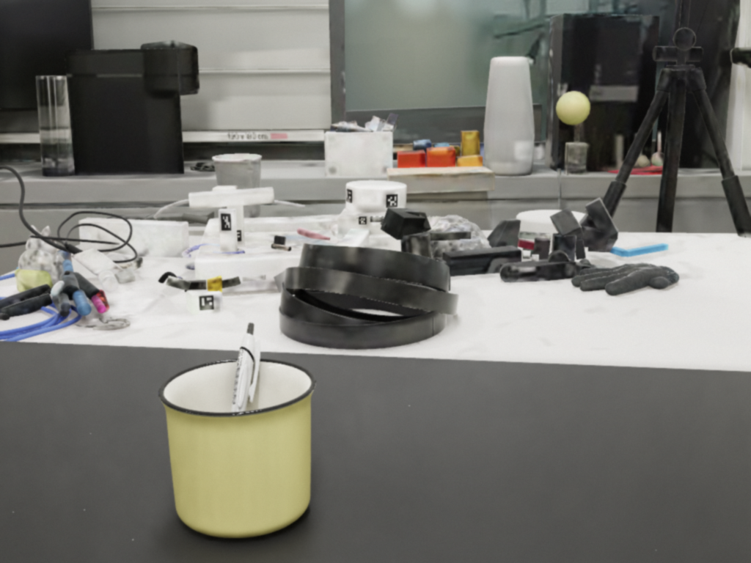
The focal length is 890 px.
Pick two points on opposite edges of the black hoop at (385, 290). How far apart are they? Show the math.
Physical size: about 24.1 cm
Endpoints: (273, 277), (458, 300)
Apparent size = sqrt((458 - 273)^2 + (300 - 277)^2) = 186 px
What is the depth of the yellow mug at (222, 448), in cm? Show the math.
Physical size: about 8.5 cm
Endpoints: (169, 448), (310, 448)
Apparent size = 310 - 169 = 141 px
Distance = focal length * physical size / apparent size = 890 * 8.5 / 141 = 53.7 cm
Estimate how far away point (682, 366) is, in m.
0.91
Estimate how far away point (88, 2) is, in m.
2.13
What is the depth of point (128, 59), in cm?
199.8
